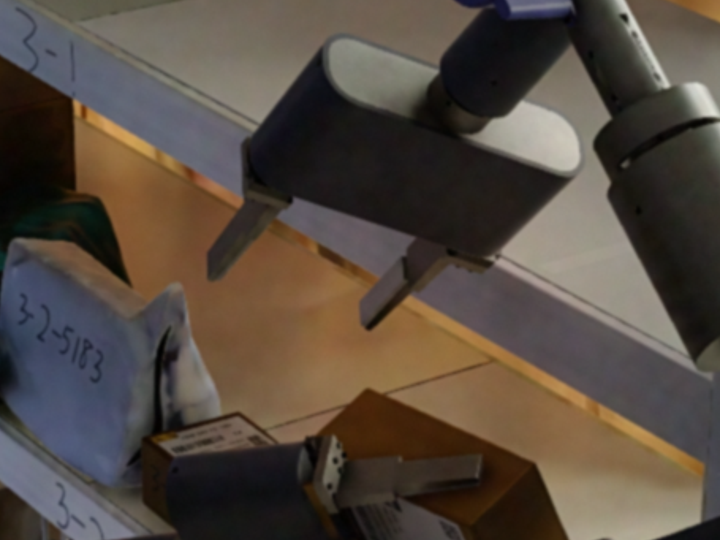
The range from the camera to the white bagged parcel at pixel (83,406) is 7.7ft.
The range from the camera to the surface at (298,10) is 7.3ft.
The range from the camera to the surface at (534,94) is 6.8ft.
The range from the camera to the surface at (249,262) is 9.0ft.
